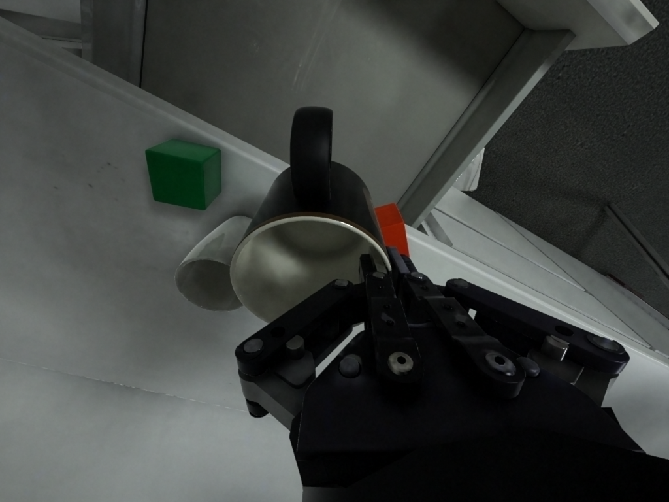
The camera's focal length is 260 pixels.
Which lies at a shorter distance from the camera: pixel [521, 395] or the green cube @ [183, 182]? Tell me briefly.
Pretty sure it's pixel [521, 395].
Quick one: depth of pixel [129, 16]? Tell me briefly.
The depth is 0.344 m.
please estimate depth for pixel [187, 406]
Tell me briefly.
About 0.564 m from the camera.
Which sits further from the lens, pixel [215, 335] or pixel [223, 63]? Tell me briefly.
Pixel [215, 335], it's more distant.
